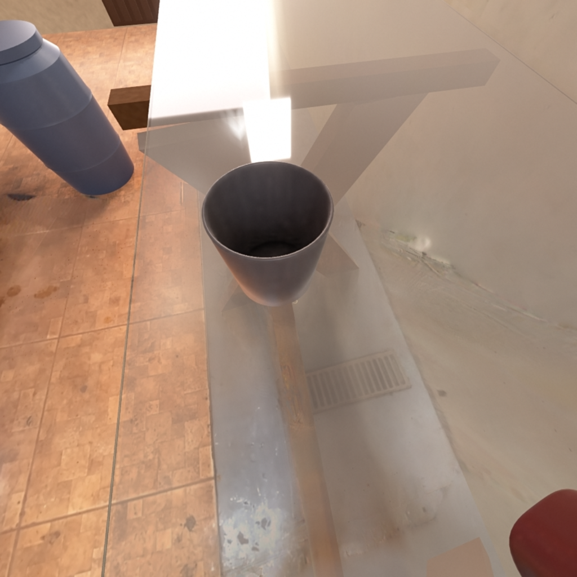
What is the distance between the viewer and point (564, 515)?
139 mm

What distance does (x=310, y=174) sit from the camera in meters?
0.164

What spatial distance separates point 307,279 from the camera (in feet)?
0.616

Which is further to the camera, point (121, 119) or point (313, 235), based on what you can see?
point (121, 119)

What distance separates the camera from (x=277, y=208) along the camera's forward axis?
8.09 inches

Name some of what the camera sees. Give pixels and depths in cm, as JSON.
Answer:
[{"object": "dark grey cup", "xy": [270, 205], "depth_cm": 20.3}]

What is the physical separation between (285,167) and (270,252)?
0.087 m

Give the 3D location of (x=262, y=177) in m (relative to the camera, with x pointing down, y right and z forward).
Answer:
(-0.085, -0.020, 0.179)

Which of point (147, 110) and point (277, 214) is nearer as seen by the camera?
point (277, 214)

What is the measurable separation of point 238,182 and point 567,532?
0.293 metres

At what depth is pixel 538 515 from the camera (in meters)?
0.147

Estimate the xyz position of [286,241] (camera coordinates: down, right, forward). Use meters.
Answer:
(-0.049, -0.002, 0.241)

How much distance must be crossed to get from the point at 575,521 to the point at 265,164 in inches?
11.43

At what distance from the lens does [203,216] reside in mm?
147

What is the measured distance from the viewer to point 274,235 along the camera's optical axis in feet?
0.771

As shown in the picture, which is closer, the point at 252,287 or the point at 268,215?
the point at 252,287

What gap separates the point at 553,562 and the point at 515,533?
24 mm

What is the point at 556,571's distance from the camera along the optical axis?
12.0cm
